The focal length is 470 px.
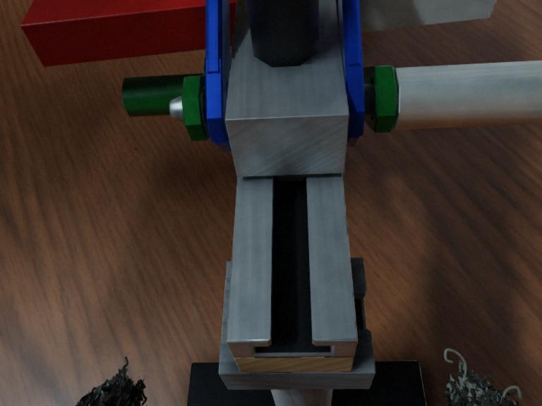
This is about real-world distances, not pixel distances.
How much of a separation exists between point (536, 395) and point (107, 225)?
0.230 meters

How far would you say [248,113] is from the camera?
92mm

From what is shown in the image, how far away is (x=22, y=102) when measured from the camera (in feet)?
1.116

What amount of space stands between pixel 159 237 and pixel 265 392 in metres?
0.107

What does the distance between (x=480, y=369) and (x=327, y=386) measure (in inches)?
5.25

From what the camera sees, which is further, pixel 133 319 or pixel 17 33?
pixel 17 33

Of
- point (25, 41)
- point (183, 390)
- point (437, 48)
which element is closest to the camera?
point (183, 390)

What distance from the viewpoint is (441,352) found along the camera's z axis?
8.56 inches

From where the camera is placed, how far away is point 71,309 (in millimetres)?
244

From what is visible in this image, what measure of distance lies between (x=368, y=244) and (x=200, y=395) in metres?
0.114

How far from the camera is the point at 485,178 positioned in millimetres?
271

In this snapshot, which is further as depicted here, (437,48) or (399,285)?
(437,48)

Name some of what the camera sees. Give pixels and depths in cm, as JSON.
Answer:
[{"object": "block", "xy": [291, 51], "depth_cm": 9.7}]

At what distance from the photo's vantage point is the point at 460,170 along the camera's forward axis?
275 millimetres

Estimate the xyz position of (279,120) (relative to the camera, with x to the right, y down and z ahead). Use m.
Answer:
(0.002, -0.016, 0.092)

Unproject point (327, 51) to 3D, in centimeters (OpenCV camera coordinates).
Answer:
(1.2, -3.2, 10.2)

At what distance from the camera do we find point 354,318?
0.287ft

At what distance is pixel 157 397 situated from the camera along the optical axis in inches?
8.50
